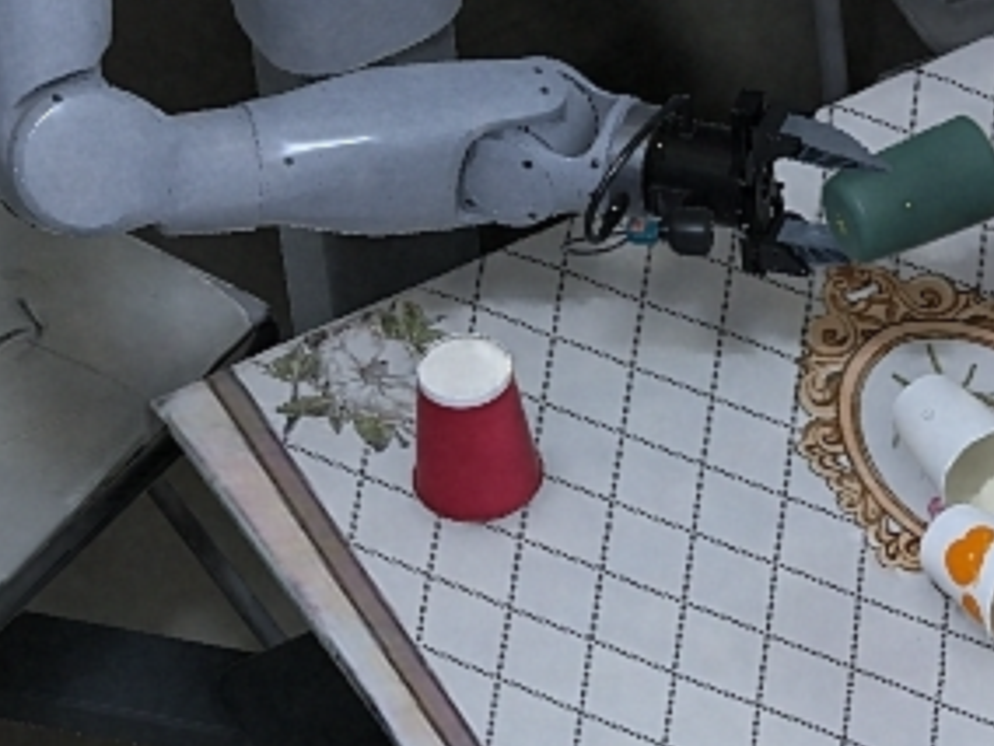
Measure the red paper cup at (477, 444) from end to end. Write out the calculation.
Actual size ≈ 12.8 cm
Edges: (477, 333), (477, 521)
Size in pixels = 521 − 333 = 188 px
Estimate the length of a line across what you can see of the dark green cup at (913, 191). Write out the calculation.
Actual size ≈ 6.9 cm
Edges: (894, 143), (933, 241)
Size in pixels = √((933 − 894)² + (241 − 143)²) = 105 px
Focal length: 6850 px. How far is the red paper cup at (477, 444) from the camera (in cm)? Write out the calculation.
Distance from the camera = focal length × actual size ÷ size in pixels = 6850 × 12.8 ÷ 188 = 466.4 cm
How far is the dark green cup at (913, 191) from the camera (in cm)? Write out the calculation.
Distance from the camera = focal length × actual size ÷ size in pixels = 6850 × 6.9 ÷ 105 = 450.1 cm
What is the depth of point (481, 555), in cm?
458.2
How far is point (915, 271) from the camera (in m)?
4.727
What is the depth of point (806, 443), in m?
4.622
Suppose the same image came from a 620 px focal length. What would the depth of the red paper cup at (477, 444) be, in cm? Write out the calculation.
Distance from the camera = focal length × actual size ÷ size in pixels = 620 × 12.8 ÷ 188 = 42.2 cm
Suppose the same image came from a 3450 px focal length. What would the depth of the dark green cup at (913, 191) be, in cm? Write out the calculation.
Distance from the camera = focal length × actual size ÷ size in pixels = 3450 × 6.9 ÷ 105 = 226.7 cm
